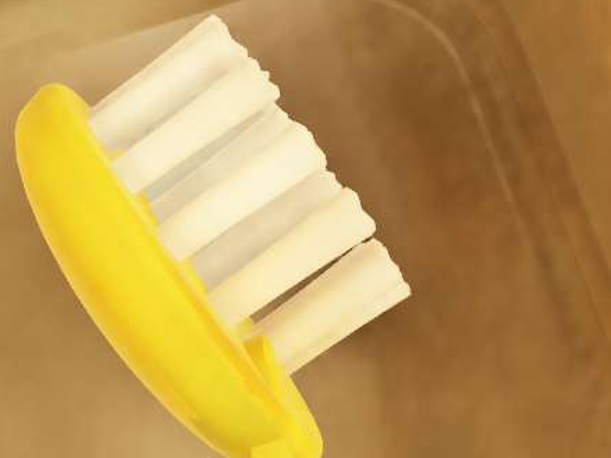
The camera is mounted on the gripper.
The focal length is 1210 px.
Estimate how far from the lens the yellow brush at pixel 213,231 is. Close to 9.5 centimetres.
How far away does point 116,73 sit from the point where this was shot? 14.8 centimetres or so.
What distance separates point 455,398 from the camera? Roughly 13.9 centimetres from the viewpoint.
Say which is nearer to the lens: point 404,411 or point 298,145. Looks like point 298,145.
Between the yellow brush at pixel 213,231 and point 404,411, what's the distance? Just about 5.2 centimetres.
